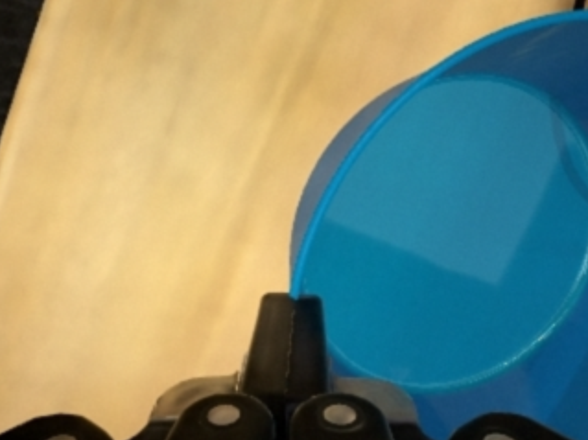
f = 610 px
[request] Am I right that the spot at pixel (319,380) is closer to the camera than the spot at pixel (246,116), or not? Yes or no?
[reply] yes
[request] Let me know whether the spot at pixel (330,91) is farther from the camera than 40 centimetres. Yes or no?
[reply] no
[request] Estimate the camera's range to the spot at pixel (367,43). A rough figure will do. Don't use digits.
[reply] twenty-four centimetres
[request] How far is the spot at pixel (50,356) away from the spot at pixel (330,91)? A rough figure will do. Don't use digits.
[reply] sixteen centimetres
[request] For the spot at pixel (118,91) and the spot at pixel (281,378), whose distance to the camera is larger?
[reply] the spot at pixel (118,91)
